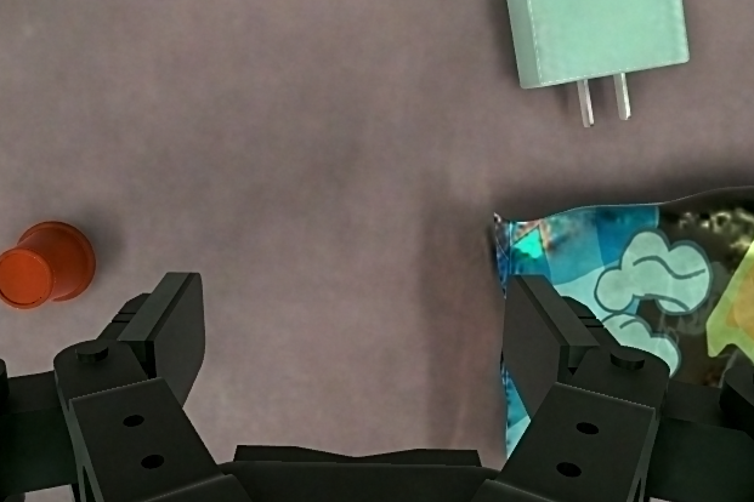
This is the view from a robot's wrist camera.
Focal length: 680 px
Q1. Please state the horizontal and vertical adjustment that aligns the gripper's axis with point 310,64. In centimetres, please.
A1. Slide 1.5 cm to the left and 4.9 cm up.

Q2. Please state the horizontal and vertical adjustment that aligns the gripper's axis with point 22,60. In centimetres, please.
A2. Slide 12.0 cm to the left and 5.0 cm up.

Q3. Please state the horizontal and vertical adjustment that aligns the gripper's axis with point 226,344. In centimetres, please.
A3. Slide 4.7 cm to the left and 5.6 cm down.

